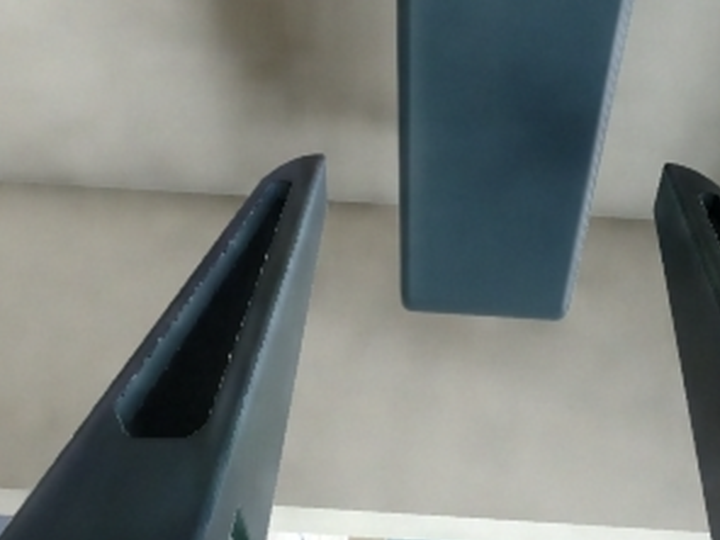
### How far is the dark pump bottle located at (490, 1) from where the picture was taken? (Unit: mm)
About 108 mm.

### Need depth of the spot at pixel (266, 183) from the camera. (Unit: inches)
About 4.4 in.

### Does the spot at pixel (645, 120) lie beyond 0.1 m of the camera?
Yes.

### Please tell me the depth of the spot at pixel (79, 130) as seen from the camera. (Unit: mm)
About 221 mm.

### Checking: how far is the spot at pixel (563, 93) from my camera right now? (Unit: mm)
About 118 mm.

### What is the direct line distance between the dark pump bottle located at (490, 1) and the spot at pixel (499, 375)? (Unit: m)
About 0.101 m.

